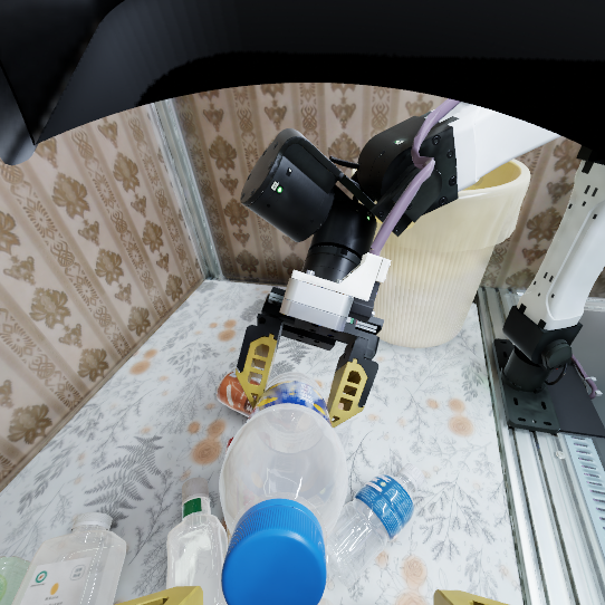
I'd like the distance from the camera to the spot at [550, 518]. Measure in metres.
Somewhere near 0.364 metres.
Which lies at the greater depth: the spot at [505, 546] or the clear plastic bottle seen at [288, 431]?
That would be the spot at [505, 546].
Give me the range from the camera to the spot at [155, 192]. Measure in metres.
Depth: 0.800 metres.
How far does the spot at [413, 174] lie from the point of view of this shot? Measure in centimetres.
Depth: 25.6 centimetres.
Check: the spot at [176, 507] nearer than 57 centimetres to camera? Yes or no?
Yes.
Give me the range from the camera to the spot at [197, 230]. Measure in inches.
It's about 35.7 inches away.
